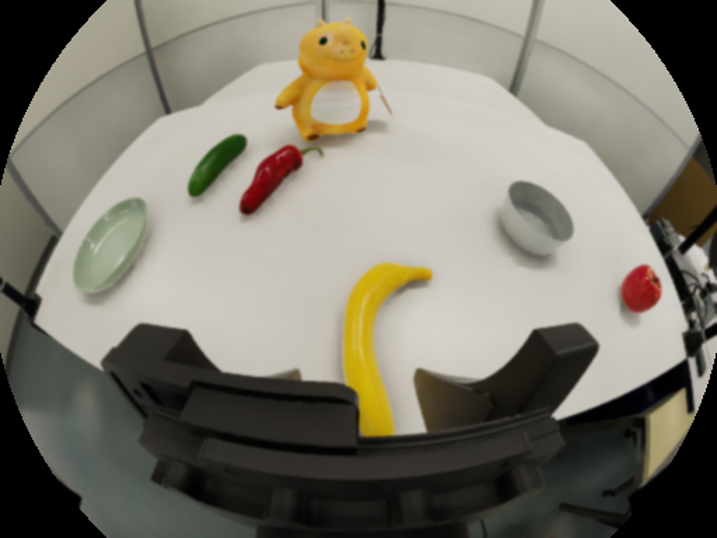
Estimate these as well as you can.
> The red apple: still ahead of the fingertips after they advance 100 mm in the direction they face?
No.
> What forward advance puts the fingertips level with the yellow banana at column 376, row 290, in millimeters? Digits only.
93
> Quick one: lateral offset from the jaws to the orange toy dinosaur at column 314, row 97, in millimeters?
69 to the left
